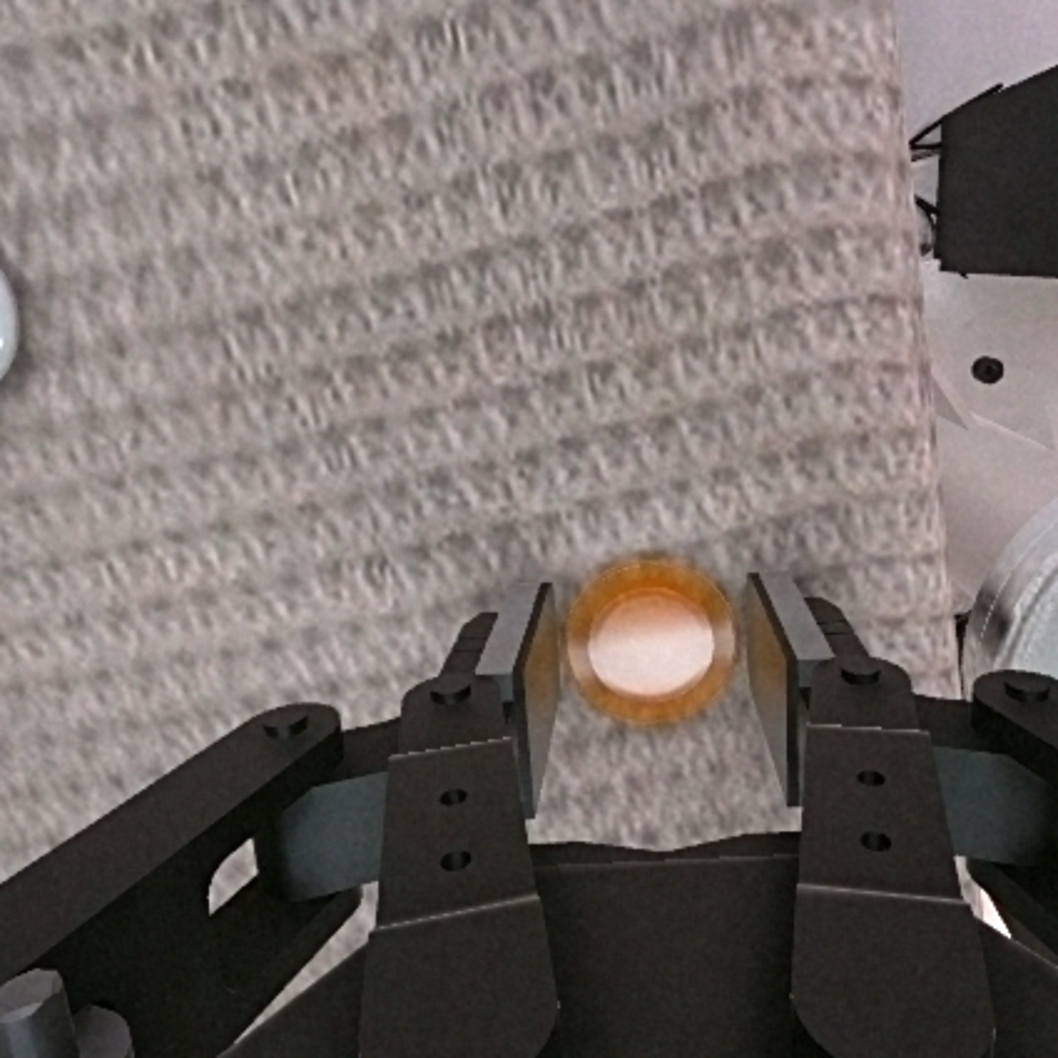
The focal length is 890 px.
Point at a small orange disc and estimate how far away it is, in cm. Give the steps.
Pixel: (633, 603)
Edges: (565, 641), (736, 641)
Size in pixels = 736 − 565 = 171 px
Physical size ≈ 2.9 cm
Distance from the camera = focal length × physical size ÷ size in pixels = 890 × 2.9 ÷ 171 = 15.1 cm
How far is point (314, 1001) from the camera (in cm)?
6.7
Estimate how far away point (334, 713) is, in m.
0.108
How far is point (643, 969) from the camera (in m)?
0.068
